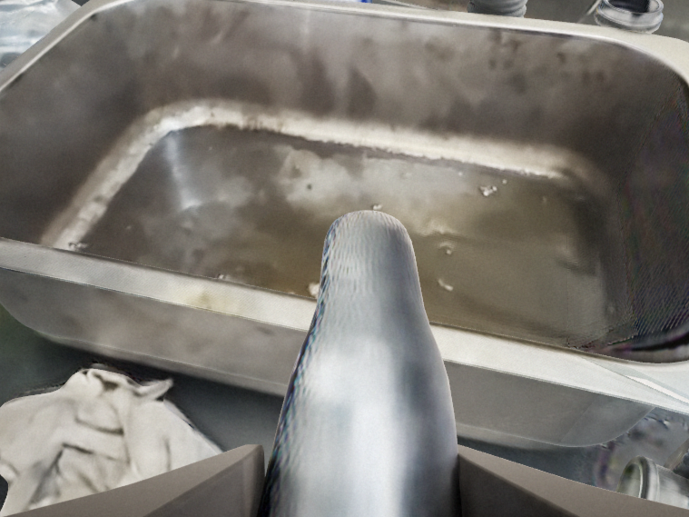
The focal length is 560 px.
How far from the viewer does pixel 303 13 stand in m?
0.48

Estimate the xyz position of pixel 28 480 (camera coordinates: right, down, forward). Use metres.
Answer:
(-0.177, 0.124, 0.312)

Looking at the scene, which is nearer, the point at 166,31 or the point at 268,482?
the point at 268,482

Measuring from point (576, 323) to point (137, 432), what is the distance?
0.31m

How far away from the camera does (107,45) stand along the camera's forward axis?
487 mm

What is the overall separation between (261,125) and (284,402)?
1.709 feet

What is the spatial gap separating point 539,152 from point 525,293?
156 millimetres

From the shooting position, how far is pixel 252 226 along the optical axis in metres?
0.48

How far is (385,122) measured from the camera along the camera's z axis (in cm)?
53.4

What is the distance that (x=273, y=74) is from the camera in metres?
0.53

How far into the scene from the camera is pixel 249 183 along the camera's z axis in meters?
0.52

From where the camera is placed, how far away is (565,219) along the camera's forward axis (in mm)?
482

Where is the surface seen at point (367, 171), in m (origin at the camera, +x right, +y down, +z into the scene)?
(0.022, -0.083, 0.530)

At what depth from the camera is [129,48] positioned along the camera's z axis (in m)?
0.51

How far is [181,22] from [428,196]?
0.911ft

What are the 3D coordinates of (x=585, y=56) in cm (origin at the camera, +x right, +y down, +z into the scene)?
(19.3, -16.1, 44.5)

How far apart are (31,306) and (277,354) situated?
16.6 centimetres

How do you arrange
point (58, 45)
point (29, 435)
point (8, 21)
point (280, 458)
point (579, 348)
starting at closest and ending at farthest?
point (280, 458)
point (29, 435)
point (579, 348)
point (58, 45)
point (8, 21)

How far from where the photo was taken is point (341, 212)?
493 millimetres

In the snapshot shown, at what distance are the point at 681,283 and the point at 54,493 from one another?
1.232 feet

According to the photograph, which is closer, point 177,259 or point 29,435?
point 29,435

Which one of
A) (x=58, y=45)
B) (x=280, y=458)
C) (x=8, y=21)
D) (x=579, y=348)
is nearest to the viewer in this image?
(x=280, y=458)

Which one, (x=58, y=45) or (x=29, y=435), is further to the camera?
(x=58, y=45)
